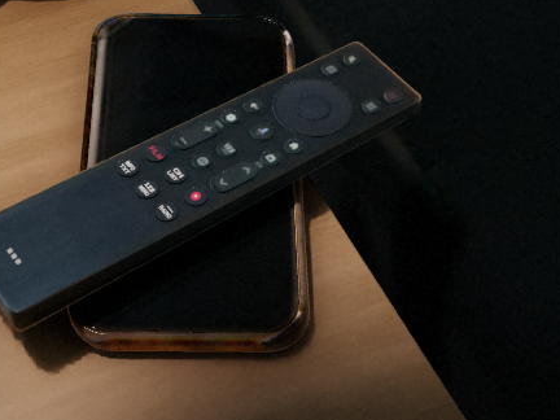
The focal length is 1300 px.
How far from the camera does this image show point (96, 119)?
508 mm

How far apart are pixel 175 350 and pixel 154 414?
24mm

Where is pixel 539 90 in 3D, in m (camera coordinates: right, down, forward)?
(0.120, -0.055, 0.599)

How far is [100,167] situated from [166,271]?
45 millimetres

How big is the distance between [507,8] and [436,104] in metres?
0.08

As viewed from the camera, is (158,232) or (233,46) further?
(233,46)

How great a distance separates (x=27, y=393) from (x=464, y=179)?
0.22 meters

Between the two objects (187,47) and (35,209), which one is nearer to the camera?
(35,209)

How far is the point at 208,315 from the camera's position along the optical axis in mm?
452

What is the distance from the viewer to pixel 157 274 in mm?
462

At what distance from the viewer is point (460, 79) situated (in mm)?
602

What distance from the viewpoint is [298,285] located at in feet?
1.51

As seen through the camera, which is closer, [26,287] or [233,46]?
[26,287]

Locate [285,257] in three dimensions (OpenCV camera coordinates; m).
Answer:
(0.002, 0.017, 0.469)

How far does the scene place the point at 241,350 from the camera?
45.0 centimetres

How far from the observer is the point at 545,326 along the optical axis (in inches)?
20.73

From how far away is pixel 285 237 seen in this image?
18.70 inches
